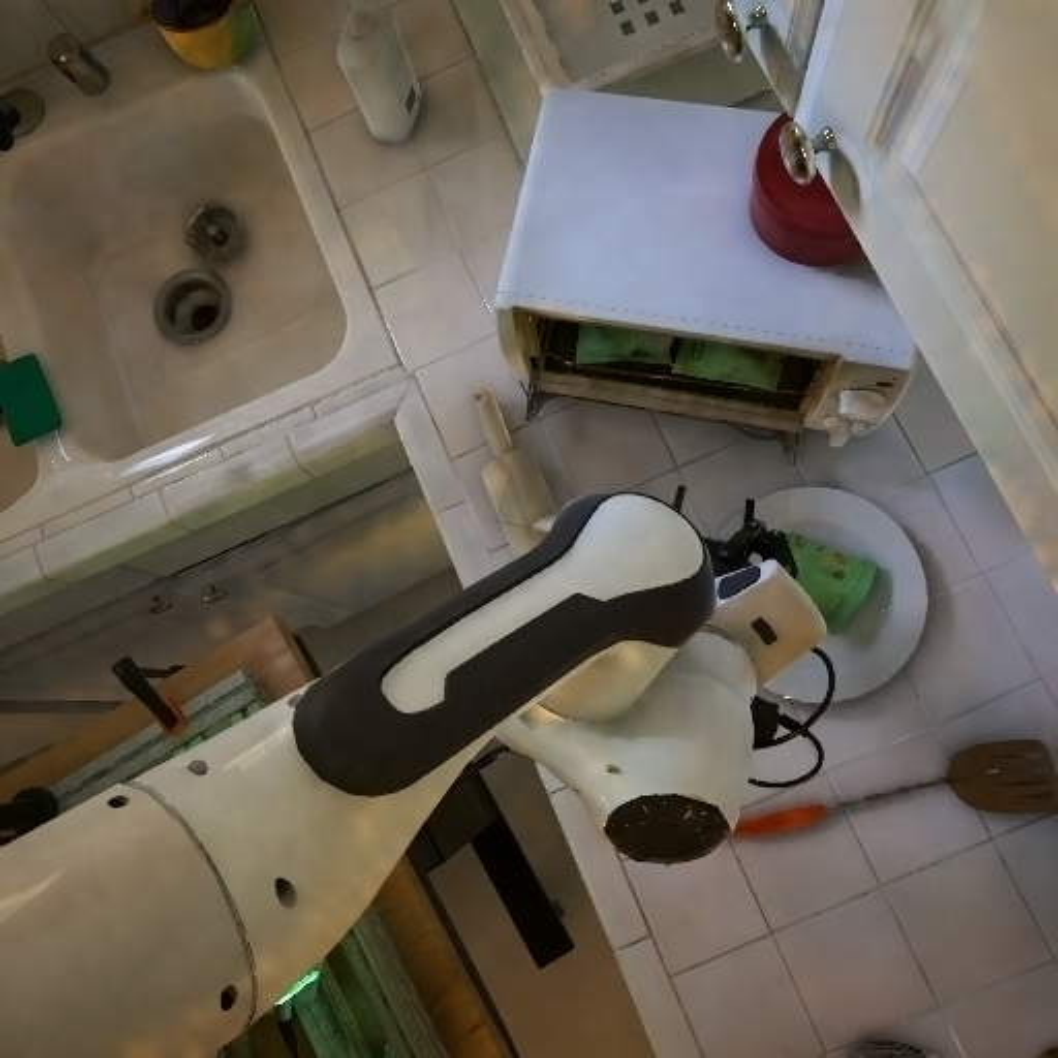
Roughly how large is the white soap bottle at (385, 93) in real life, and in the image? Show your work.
Actual size ≈ 14.6 cm
Edge pixels: (355, 8), (402, 140)
Size in pixels = sqrt((402 - 355)^2 + (140 - 8)^2) = 140 px
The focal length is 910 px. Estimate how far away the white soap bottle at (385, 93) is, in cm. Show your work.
Depth = focal length * actual size / size in pixels = 910 * 14.6 / 140 = 94.9 cm
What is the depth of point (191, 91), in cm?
112.6
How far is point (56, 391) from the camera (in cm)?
109.1
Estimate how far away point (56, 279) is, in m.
1.20
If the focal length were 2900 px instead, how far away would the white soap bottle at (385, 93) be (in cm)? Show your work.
Depth = focal length * actual size / size in pixels = 2900 * 14.6 / 140 = 302.4 cm
